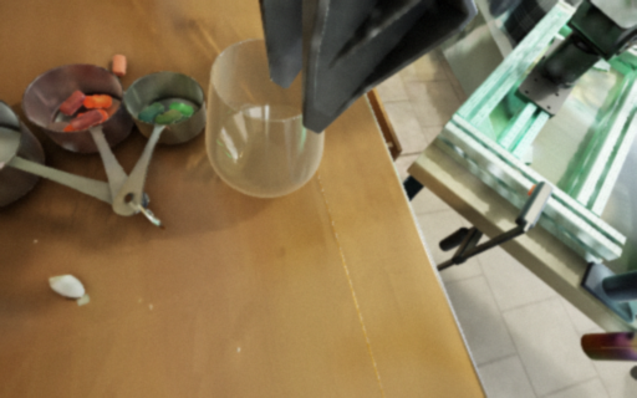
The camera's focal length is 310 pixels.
Input: Range to the green jelly sweet located at (156, 107)?
Output: ~284 millimetres.
Input: Is it the metal measuring cups located at (35, 107) or the point at (485, 335) that's farther from the camera?
Output: The point at (485, 335).
Input: Check whether the point at (225, 241) lies at a greater depth than the point at (458, 118).
Output: No.
Input: The orange jelly sweet located at (96, 103) or the point at (548, 310), which one's closer?
Output: The orange jelly sweet located at (96, 103).
Input: Figure out whether the point at (253, 244) or the point at (92, 52) is nearer the camera.
Output: The point at (253, 244).
Input: Can you tell how far the point at (557, 393) is from the camera?
Output: ~1104 millimetres.
